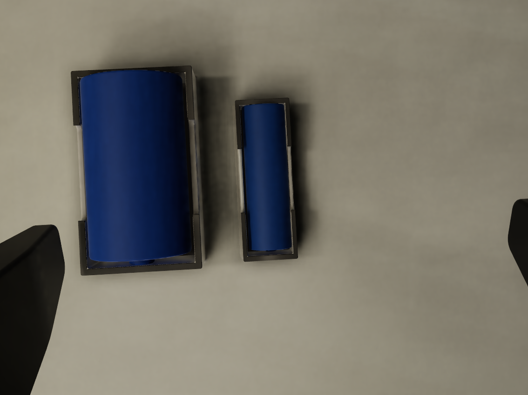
Does the thin blue cylinder at column 271, row 165 lie closer than 6 centimeters to the tips of the claw? Answer yes or no.
Answer:
no
How far left/right must the TCP travel to sit in line with the spot at pixel column 447, row 171?
Answer:
6.8 centimeters to the right
How far should the end effector advance along its axis to be level with the large blue cylinder at column 132, row 130?
Answer:
6.8 centimeters
How far above or below the gripper's pointing line is the spot at pixel column 140, row 238 in the wrist camera image?
Answer:
3.0 centimeters down
How far to go forward till I'm level with the spot at pixel column 447, row 171?
Answer:
9.0 centimeters
Estimate the left/right move needed to align the gripper with the large blue cylinder at column 132, row 130.
Answer:
4.0 centimeters to the left
What's the along-axis gap between the gripper tips and the spot at pixel column 132, row 129?
Answer:
6.8 centimeters
Is the spot at pixel column 132, row 129 to the gripper's left or to its right?
Answer:
left
